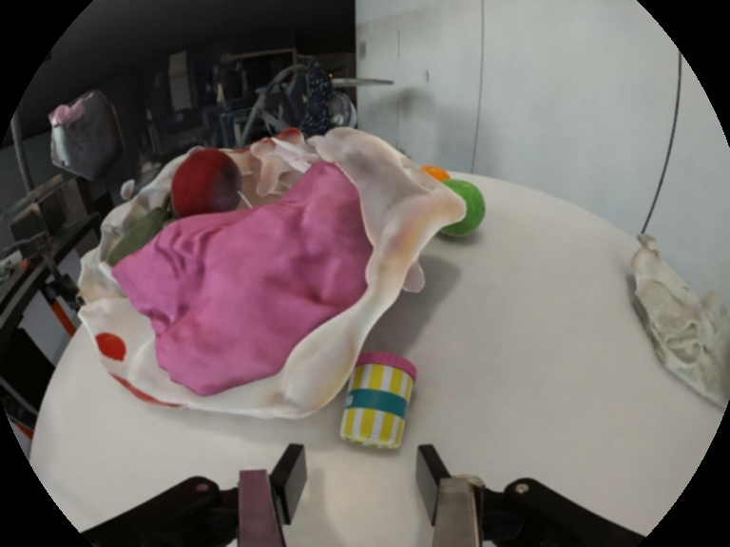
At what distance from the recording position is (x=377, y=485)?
11.9 cm

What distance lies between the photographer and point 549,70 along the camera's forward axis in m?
0.690

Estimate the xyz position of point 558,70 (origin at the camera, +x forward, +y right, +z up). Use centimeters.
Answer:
(65.3, 79.2, 83.1)

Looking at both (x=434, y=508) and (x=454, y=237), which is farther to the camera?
(x=454, y=237)

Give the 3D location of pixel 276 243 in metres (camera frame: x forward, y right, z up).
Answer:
(0.147, -0.051, 0.017)

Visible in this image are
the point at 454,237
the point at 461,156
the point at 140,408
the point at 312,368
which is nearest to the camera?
the point at 312,368

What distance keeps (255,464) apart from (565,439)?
209 mm

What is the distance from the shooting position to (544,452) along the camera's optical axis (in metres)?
0.120

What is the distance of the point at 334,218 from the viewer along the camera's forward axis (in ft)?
0.535

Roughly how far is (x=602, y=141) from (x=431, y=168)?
2.846 feet

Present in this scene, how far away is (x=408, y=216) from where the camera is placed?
0.478ft

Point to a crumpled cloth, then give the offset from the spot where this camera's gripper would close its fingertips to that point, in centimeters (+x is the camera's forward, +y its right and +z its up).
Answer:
(652, 277), offset (8.6, 36.4, 8.5)

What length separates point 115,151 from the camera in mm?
678

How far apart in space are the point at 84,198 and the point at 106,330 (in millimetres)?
1185

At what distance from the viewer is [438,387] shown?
17.1 centimetres

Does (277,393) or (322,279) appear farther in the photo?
(322,279)

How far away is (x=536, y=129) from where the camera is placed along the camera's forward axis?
2.933 ft

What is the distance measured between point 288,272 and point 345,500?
0.451 ft

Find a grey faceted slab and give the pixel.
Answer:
(105,147)
